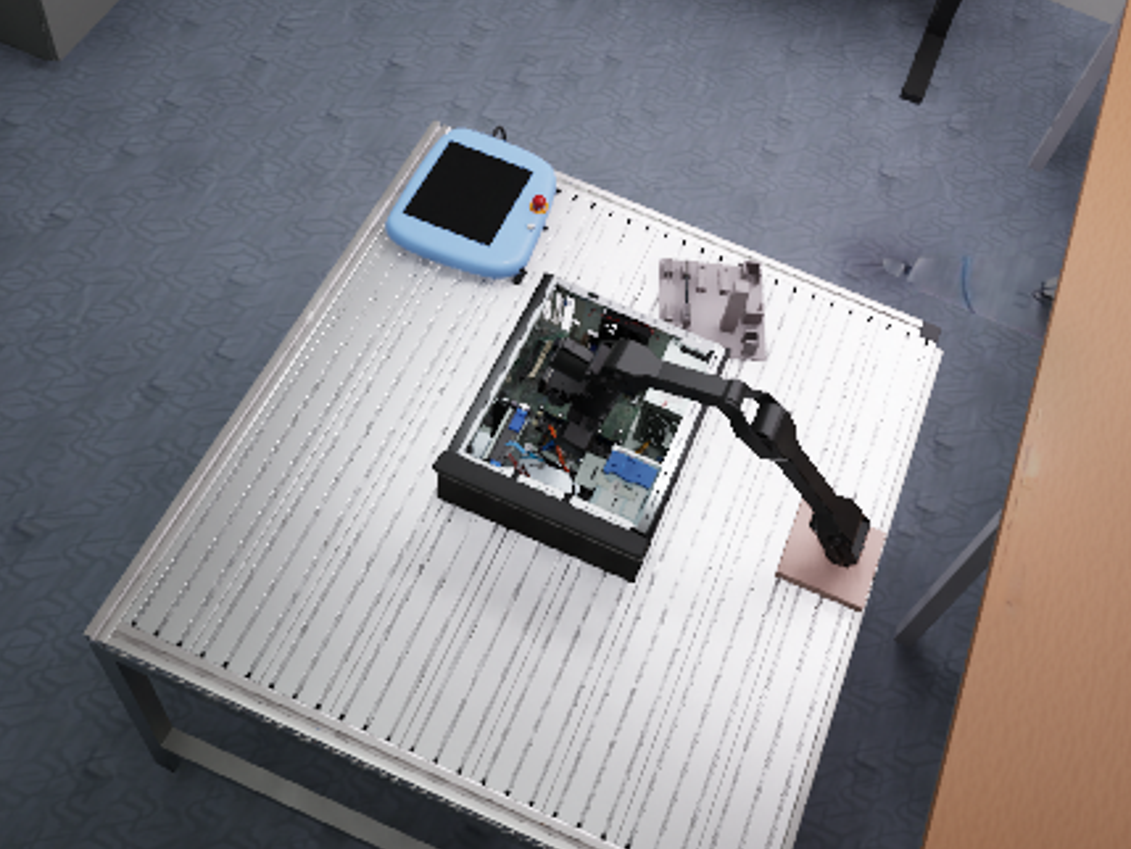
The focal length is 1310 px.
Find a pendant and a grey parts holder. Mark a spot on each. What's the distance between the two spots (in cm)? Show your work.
Pendant: pixel (494, 233), depth ≈ 252.1 cm
Grey parts holder: pixel (728, 312), depth ≈ 246.9 cm
Difference in the image plane ≈ 47.2 cm
Depth difference = 252.1 − 246.9 = 5.2 cm
Distance = √(difference in the image plane² + depth difference²) = √(47.2² + 5.2²) = 47.5 cm
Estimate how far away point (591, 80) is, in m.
3.90
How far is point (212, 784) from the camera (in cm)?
265.7
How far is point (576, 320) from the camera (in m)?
2.41
